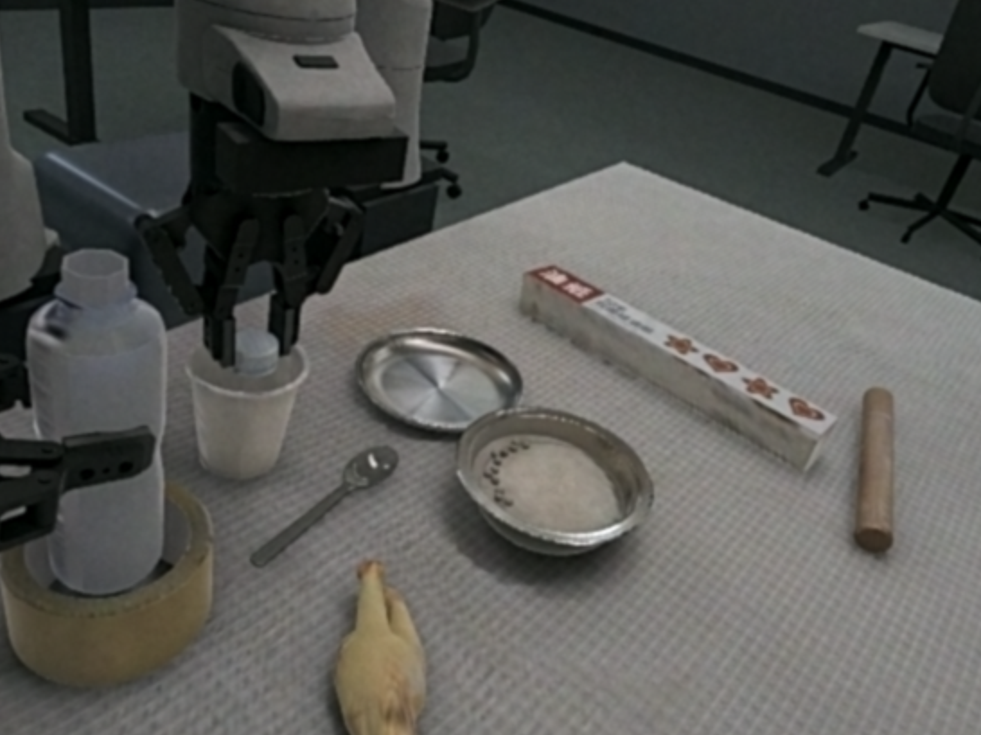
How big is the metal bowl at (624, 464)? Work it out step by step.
Physical size ~ 13.3 cm
Edge pixels: (461, 436), (638, 524)
Size in the image = sqrt((638 - 461)**2 + (524 - 436)**2) = 198 px
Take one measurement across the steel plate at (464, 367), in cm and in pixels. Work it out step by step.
Physical size ~ 13.9 cm
Edge pixels: (357, 380), (524, 380)
Size in the image = 524 - 357 = 167 px
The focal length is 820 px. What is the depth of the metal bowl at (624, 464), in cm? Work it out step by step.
Distance from the camera = focal length * physical size / size in the image = 820 * 13.3 / 198 = 55.1 cm
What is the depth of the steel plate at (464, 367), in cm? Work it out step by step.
Distance from the camera = focal length * physical size / size in the image = 820 * 13.9 / 167 = 68.3 cm
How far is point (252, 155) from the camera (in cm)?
37.2
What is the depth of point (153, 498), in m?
0.401
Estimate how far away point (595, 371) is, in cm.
75.4
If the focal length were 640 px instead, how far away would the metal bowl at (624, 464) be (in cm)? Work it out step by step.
Distance from the camera = focal length * physical size / size in the image = 640 * 13.3 / 198 = 43.0 cm
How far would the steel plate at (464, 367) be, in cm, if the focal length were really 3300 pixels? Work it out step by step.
Distance from the camera = focal length * physical size / size in the image = 3300 * 13.9 / 167 = 274.7 cm
